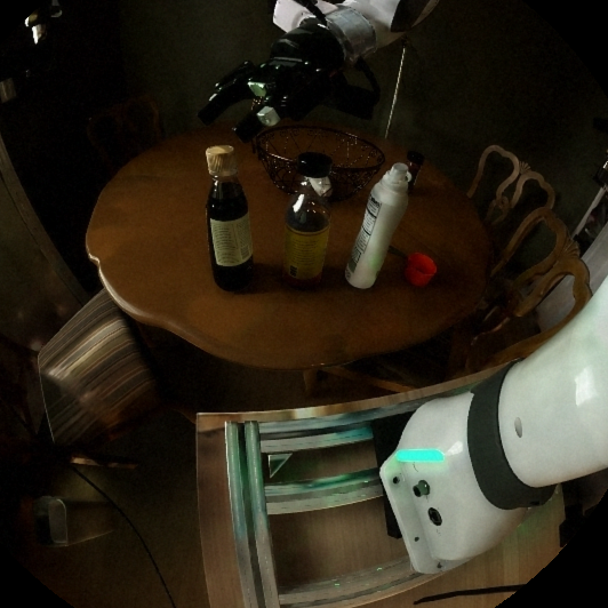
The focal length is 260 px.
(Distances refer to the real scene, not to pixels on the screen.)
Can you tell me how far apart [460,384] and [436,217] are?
437 millimetres

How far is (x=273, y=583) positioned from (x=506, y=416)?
0.901 feet

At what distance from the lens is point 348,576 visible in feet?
0.599

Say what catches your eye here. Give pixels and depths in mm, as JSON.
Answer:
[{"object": "wire basket", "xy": [284, 159], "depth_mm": 439}, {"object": "dark sauce bottle", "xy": [238, 234], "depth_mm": 308}, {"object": "chair", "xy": [501, 199], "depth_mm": 982}, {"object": "bin", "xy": [93, 514], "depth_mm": 477}, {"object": "white spray bottle", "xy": [390, 200], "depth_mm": 289}]

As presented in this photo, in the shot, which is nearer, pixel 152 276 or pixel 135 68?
pixel 152 276

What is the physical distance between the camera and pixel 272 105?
18.2 cm

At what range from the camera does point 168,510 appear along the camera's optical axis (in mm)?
683

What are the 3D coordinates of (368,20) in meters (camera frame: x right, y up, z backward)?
(0.083, 0.318, -0.160)

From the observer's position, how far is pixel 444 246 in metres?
0.530

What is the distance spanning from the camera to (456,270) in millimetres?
486

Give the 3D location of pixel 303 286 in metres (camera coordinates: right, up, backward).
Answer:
(-0.001, 0.027, -0.394)

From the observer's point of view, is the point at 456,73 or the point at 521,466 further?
the point at 456,73

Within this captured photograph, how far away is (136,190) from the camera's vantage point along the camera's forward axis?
0.550 m

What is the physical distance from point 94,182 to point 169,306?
122.2cm

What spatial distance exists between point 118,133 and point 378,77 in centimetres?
129.2

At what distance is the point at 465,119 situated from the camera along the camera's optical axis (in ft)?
2.986

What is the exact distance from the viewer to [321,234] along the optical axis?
1.055 feet

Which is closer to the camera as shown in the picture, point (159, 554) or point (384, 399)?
point (384, 399)
